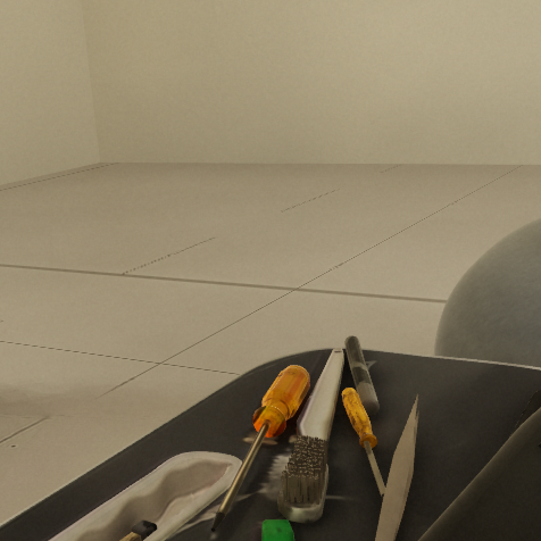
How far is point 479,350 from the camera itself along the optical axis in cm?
62.0

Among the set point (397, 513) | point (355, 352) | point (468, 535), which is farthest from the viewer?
point (355, 352)

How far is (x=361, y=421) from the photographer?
0.38 metres

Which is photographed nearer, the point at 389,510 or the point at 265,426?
the point at 389,510

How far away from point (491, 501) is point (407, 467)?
0.07 meters

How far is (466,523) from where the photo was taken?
25.4cm

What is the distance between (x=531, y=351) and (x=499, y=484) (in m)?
0.32

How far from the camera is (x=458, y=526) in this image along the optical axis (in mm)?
252

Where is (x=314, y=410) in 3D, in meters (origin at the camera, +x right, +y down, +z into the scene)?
(0.019, 0.060, 0.399)

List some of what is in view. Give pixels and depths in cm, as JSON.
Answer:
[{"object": "silver tweezers", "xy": [398, 472], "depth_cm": 33.3}, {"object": "yellow screwdriver", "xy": [271, 416], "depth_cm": 38.4}, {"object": "grey cylinder", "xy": [367, 397], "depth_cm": 40.2}, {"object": "white cleaning brush", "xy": [311, 433], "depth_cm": 37.6}]

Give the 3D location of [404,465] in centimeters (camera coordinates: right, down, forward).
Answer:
(4.9, 7.1, 33.7)

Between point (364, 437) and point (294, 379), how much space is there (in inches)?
2.27

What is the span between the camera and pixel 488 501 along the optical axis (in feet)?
0.87

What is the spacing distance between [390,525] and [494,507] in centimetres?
5.2

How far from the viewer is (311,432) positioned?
0.38 meters

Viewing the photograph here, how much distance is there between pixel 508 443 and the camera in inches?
12.13

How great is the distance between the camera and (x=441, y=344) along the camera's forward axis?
26.90 inches

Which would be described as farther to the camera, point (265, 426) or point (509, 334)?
point (509, 334)
